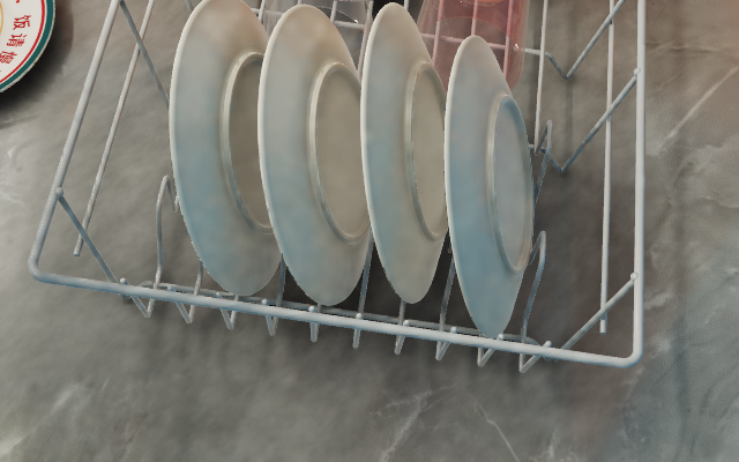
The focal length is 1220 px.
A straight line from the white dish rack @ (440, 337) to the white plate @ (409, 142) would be 11.5 cm long.
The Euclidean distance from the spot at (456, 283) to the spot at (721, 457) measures 19.5 cm.
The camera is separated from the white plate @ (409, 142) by 68.2 cm.
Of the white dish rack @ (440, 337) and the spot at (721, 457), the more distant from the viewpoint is the spot at (721, 457).
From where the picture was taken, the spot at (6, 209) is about 79.5 cm away.
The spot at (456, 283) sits 79.1 cm from the camera.
